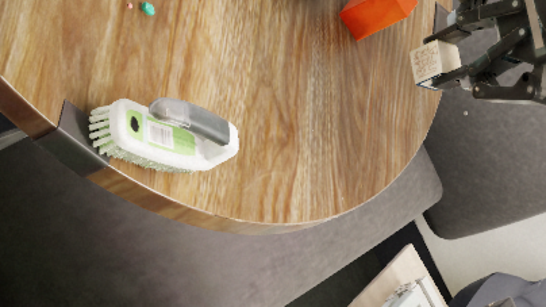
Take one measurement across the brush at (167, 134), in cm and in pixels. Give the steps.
Actual span: about 11.0 cm
Edge pixels: (89, 120), (237, 148)
Span in the image = sqrt((237 - 89)^2 + (148 - 120)^2) = 151 px
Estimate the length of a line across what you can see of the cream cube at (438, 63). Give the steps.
Actual span: about 4.1 cm
Edge pixels: (412, 69), (459, 60)
Span in the image = sqrt((459 - 412)^2 + (69 - 60)^2) = 48 px
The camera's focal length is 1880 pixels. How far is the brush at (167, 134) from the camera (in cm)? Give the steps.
Depth = focal length * actual span / span in the image = 1880 * 11.0 / 151 = 137.0 cm
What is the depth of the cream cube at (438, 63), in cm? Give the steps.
Depth = focal length * actual span / span in the image = 1880 * 4.1 / 48 = 160.6 cm
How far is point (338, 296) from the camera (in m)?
3.232
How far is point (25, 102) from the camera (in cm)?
131.0
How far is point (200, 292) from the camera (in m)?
2.431
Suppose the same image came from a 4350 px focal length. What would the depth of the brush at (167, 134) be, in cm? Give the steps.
Depth = focal length * actual span / span in the image = 4350 * 11.0 / 151 = 316.9 cm
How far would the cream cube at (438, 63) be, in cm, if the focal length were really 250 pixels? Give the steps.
Depth = focal length * actual span / span in the image = 250 * 4.1 / 48 = 21.4 cm
